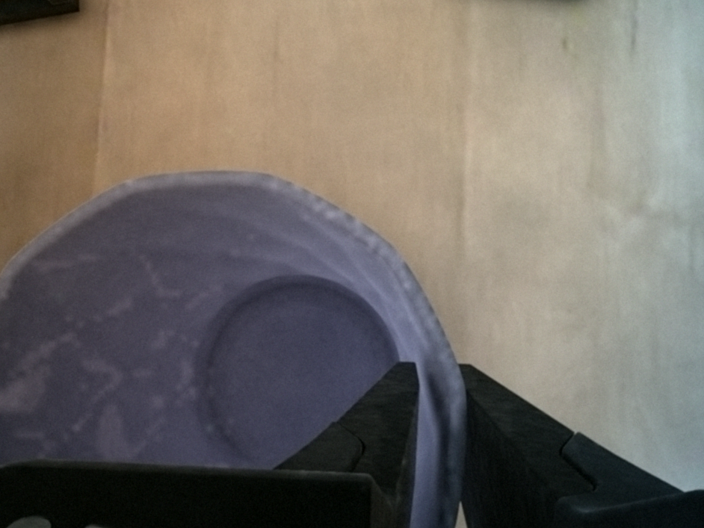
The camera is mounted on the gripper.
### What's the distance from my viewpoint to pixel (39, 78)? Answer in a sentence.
I'd say 225 mm.

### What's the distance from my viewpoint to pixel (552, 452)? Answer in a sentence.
I'd say 67 mm.

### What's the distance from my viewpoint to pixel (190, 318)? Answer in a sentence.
I'd say 164 mm.

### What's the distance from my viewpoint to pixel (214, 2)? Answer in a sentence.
I'd say 221 mm.

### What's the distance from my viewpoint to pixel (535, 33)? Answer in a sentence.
I'd say 206 mm.

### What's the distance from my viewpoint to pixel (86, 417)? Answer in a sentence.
I'd say 125 mm.

